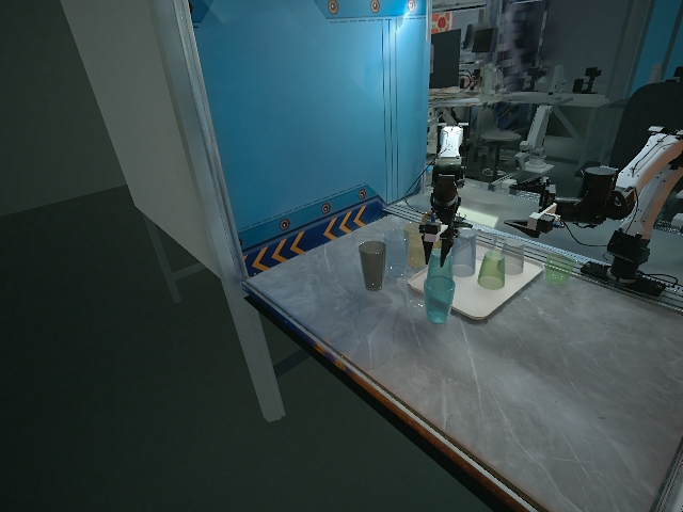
Can you estimate how far the grey glass seen at <372, 273> is from the clear blue glass seen at <395, 252>? Answer in a sentence.
The grey glass seen at <372, 273> lies at a distance from the clear blue glass seen at <395, 252> of about 4.1 inches.
Which sits in front relative to the camera, the teal glass seen at <441, 302> or the clear blue glass seen at <395, 252>? Answer in a sentence.
Comparing the teal glass seen at <441, 302> with the clear blue glass seen at <395, 252>, the nearer to the camera is the teal glass.
Can you tell how far the grey glass seen at <372, 273> is from the camera? Answer in a sentence.
The grey glass seen at <372, 273> sits 44.4 inches from the camera.
Using depth, how far is the green glass seen at <558, 276> from the teal glass seen at <441, 302>? Answer in a sentence.
The actual distance between the green glass seen at <558, 276> and the teal glass seen at <441, 302> is close to 15.8 inches.
